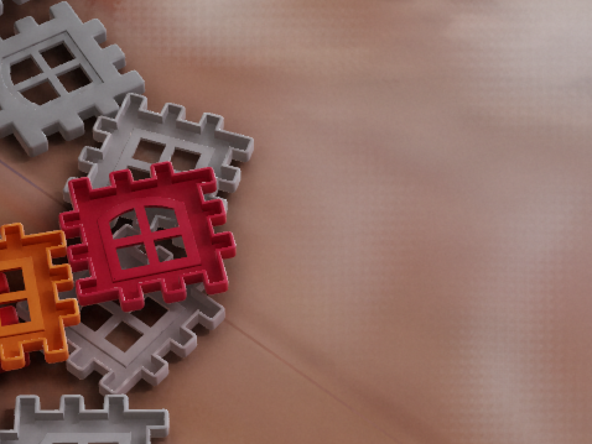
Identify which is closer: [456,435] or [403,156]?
[456,435]

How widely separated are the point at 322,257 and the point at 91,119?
0.326ft

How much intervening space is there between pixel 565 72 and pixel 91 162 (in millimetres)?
171

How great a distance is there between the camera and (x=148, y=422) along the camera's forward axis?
81.5 cm

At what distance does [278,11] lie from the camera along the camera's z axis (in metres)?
0.92

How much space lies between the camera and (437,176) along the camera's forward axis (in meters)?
0.88

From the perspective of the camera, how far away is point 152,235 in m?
0.85

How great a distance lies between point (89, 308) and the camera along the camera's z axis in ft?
2.77

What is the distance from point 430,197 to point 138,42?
123mm

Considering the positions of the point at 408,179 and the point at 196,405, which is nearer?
the point at 196,405

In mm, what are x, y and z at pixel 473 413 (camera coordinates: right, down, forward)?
(57, 61, 820)

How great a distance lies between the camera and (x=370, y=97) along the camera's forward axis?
2.949 feet

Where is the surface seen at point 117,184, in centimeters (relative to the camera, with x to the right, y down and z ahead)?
(-6.0, -1.2, 86.5)

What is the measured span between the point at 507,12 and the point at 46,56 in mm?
166

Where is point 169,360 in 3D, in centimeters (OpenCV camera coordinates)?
(-4.1, 4.5, 83.2)

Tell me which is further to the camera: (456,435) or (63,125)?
(63,125)

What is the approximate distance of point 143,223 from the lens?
85.4 centimetres

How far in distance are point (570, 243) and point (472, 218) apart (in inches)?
1.34

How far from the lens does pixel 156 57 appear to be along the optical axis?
90.9 centimetres

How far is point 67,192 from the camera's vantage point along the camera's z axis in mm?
865

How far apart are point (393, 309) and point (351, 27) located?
12.4cm
